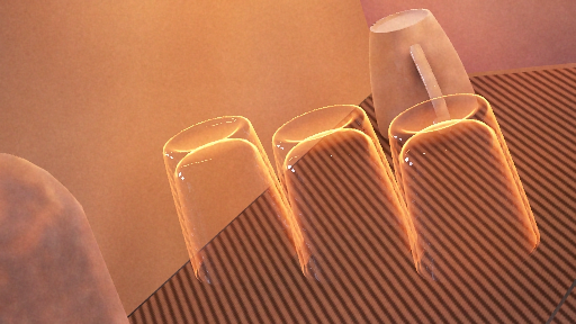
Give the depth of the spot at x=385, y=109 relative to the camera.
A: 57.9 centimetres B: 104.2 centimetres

B

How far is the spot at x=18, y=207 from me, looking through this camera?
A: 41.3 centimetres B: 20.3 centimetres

A

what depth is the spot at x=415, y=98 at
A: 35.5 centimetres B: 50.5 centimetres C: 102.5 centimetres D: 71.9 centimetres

C

